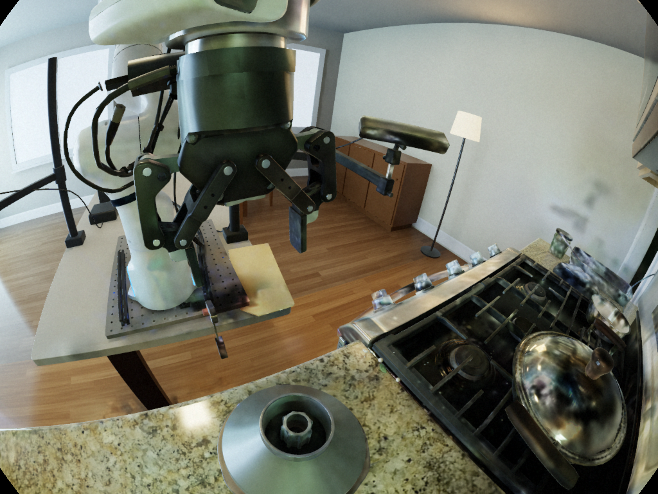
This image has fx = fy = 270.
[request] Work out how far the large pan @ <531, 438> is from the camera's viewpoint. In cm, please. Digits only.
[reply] 18.4
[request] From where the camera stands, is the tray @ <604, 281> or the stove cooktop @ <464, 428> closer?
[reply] stove cooktop
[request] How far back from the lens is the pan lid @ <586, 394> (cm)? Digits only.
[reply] 21.8
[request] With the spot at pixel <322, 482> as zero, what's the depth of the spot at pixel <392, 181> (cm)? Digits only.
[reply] 36.9
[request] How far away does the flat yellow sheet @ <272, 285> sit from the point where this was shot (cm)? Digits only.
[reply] 65.3
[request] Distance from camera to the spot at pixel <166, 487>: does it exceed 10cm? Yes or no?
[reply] yes
